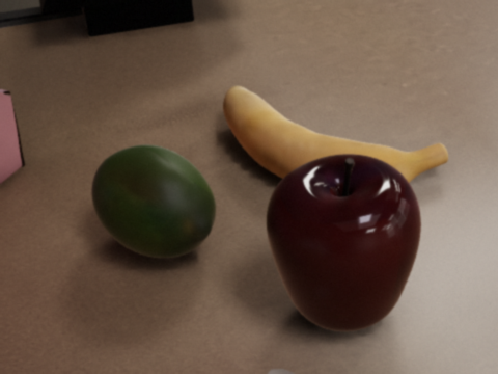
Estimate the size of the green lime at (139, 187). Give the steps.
Physical span ≈ 7.1 cm
Endpoints: (108, 156), (198, 246)
Span in pixels = √((198 − 108)² + (246 − 156)²) = 127 px
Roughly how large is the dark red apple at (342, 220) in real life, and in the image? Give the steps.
Physical span ≈ 8.5 cm
Endpoints: (321, 158), (376, 322)
Span in pixels = √((376 − 321)² + (322 − 158)²) = 173 px
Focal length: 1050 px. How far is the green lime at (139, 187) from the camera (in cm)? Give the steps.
Distance = focal length × physical span ÷ span in pixels = 1050 × 7.1 ÷ 127 = 58.7 cm
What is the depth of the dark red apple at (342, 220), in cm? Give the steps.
Distance = focal length × physical span ÷ span in pixels = 1050 × 8.5 ÷ 173 = 51.6 cm
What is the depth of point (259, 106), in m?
0.663
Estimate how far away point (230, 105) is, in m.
0.677
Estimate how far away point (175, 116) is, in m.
0.726
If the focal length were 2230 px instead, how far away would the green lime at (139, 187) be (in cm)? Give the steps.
Distance = focal length × physical span ÷ span in pixels = 2230 × 7.1 ÷ 127 = 124.7 cm
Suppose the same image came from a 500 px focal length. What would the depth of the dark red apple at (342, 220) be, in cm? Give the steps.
Distance = focal length × physical span ÷ span in pixels = 500 × 8.5 ÷ 173 = 24.6 cm
